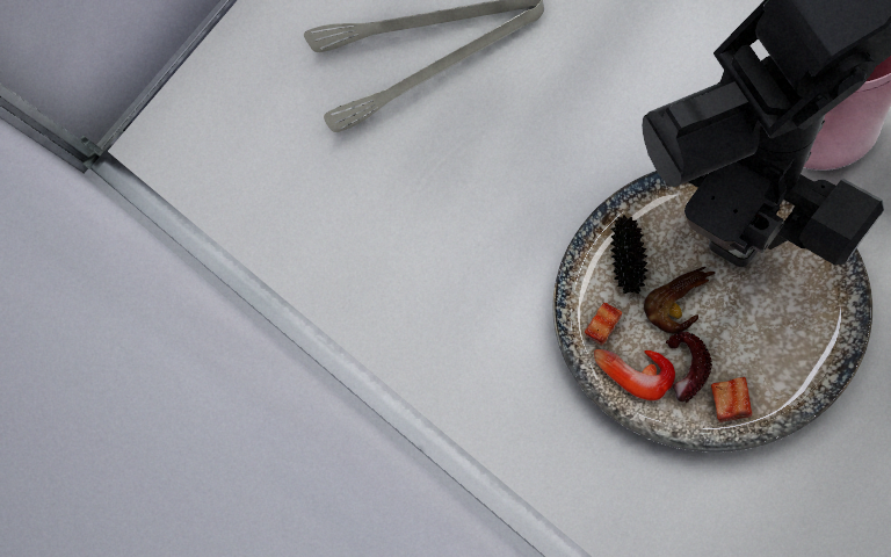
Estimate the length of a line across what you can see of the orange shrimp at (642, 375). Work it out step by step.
True size ≈ 6.1 cm
Edge pixels: (606, 374), (675, 376)
Size in the image = √((675 - 606)² + (376 - 374)²) = 69 px
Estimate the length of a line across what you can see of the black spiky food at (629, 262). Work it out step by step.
True size ≈ 7.7 cm
Edge pixels: (624, 214), (633, 292)
Size in the image = √((633 - 624)² + (292 - 214)²) = 79 px
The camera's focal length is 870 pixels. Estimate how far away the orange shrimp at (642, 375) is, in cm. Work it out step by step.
Depth = focal length · true size / size in the image = 870 · 6.1 / 69 = 76.9 cm
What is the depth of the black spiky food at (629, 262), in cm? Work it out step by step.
Depth = focal length · true size / size in the image = 870 · 7.7 / 79 = 84.8 cm
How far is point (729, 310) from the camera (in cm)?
79.4
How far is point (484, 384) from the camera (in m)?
0.84
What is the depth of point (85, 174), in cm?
106.5
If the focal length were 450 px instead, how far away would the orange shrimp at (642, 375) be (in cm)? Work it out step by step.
Depth = focal length · true size / size in the image = 450 · 6.1 / 69 = 39.8 cm
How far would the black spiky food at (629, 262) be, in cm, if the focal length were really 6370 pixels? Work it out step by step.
Depth = focal length · true size / size in the image = 6370 · 7.7 / 79 = 620.9 cm
